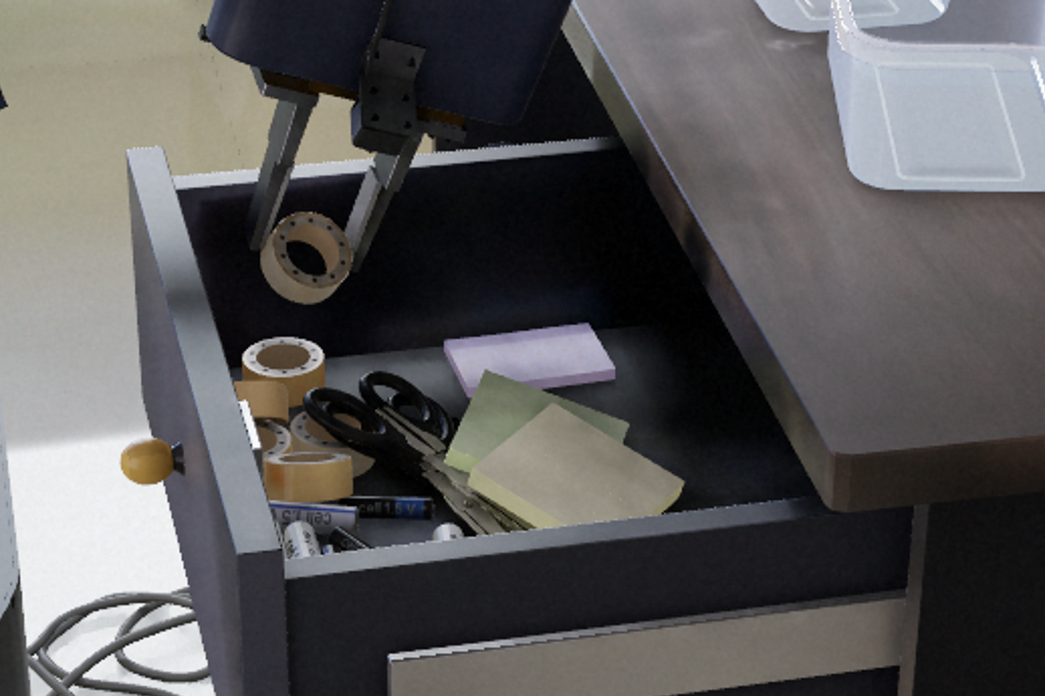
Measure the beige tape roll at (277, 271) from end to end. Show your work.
True span ≈ 4.5 cm
Opposite edges: (274, 290), (338, 226)
Apparent span = √((338 − 274)² + (290 − 226)²) = 91 px
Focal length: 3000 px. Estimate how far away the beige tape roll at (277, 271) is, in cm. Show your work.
Distance = focal length × true span / apparent span = 3000 × 4.5 / 91 = 148.4 cm
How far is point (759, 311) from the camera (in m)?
1.243
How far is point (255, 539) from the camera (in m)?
1.169
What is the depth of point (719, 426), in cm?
148.3
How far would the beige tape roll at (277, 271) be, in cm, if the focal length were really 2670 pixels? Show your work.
Distance = focal length × true span / apparent span = 2670 × 4.5 / 91 = 132.0 cm
